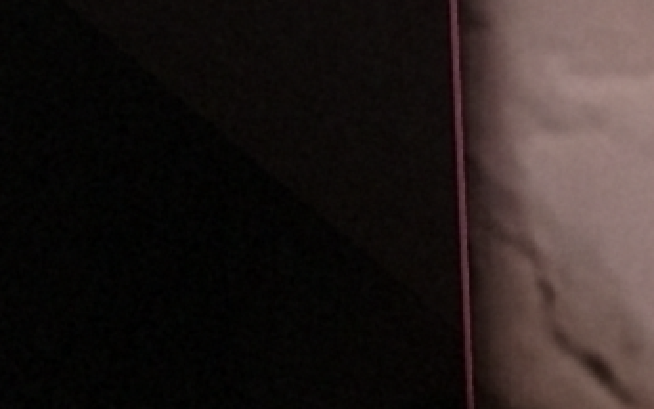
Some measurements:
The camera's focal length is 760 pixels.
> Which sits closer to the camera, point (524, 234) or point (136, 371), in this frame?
Pretty sure it's point (136, 371).
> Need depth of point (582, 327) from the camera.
It's about 12.5 cm away.
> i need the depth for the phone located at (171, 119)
Estimated at 10.7 cm.
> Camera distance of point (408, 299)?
I'd say 11.2 cm.
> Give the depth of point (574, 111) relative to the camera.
12.8 cm, roughly.
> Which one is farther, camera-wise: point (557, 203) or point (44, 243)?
Probably point (557, 203).
